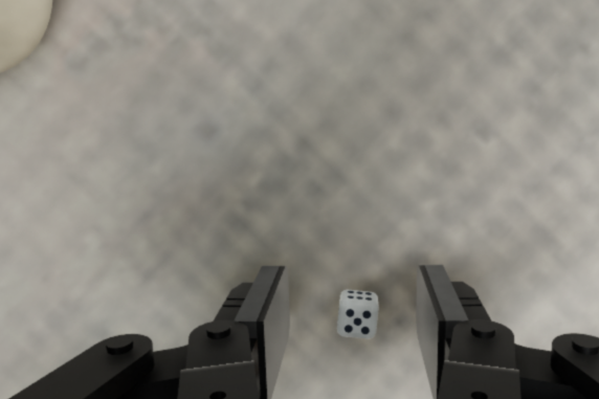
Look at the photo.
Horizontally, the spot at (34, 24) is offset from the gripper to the left.
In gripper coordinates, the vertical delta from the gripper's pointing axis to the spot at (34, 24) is 7.6 centimeters up.
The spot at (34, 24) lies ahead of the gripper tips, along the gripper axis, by 0.9 centimeters.
